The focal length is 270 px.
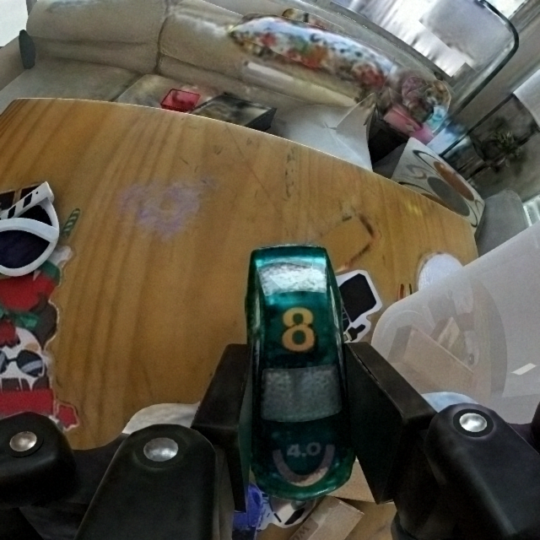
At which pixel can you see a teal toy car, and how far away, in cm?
[318, 423], 5.6 cm

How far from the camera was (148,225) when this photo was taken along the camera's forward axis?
0.147 metres

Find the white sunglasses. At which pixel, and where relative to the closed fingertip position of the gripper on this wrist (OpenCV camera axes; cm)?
[39, 240], offset (-13.9, -4.6, 4.7)

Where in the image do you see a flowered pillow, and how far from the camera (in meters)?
(294, 35), 0.787 meters

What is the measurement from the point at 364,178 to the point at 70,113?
0.252 m

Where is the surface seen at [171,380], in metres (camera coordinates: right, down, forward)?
(-0.050, 0.056, 0.125)

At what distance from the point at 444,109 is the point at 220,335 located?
1.547 m

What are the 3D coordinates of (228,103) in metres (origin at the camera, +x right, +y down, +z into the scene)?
(-0.154, -0.616, 0.881)

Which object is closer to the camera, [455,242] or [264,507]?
[264,507]

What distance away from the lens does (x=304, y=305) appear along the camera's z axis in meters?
0.064

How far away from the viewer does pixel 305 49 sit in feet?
2.657

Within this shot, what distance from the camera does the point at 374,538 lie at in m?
0.120

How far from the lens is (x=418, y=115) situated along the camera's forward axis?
1.047 meters

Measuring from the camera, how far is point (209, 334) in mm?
139

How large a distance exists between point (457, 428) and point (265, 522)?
0.153 m

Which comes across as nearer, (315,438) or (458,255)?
(315,438)

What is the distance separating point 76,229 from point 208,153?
10.1cm

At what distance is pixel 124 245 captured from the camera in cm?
13.8

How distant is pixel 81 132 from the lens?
0.149 meters

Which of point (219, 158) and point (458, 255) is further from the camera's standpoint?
point (458, 255)
